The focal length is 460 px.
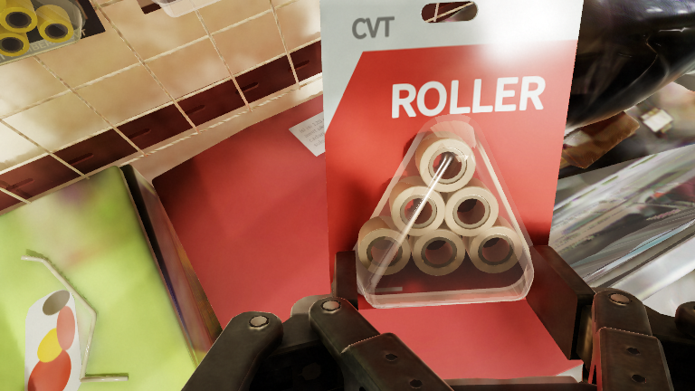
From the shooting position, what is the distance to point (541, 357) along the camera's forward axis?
35.9 centimetres

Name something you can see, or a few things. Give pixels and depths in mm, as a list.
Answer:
- beige wire hook (91, 312): 331 mm
- wire rack (99, 8): 266 mm

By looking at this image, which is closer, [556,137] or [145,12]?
[556,137]

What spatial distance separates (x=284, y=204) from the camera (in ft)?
1.393

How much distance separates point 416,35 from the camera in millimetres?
140

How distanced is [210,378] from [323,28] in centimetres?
10.1

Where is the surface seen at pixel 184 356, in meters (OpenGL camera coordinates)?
(-0.114, -0.112, -0.320)

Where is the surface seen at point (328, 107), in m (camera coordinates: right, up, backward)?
(-0.006, 0.028, -0.148)

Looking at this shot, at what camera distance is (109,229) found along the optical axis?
36.2 cm

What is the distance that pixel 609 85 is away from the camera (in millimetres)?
386

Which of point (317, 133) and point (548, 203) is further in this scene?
point (317, 133)

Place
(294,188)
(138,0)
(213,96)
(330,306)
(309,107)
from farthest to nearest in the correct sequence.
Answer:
(309,107), (294,188), (213,96), (138,0), (330,306)

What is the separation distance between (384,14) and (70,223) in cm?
33.5

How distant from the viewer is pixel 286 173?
1.442 feet

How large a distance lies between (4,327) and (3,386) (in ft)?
0.136

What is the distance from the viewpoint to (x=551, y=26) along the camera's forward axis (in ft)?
0.457

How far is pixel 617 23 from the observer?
1.228 ft
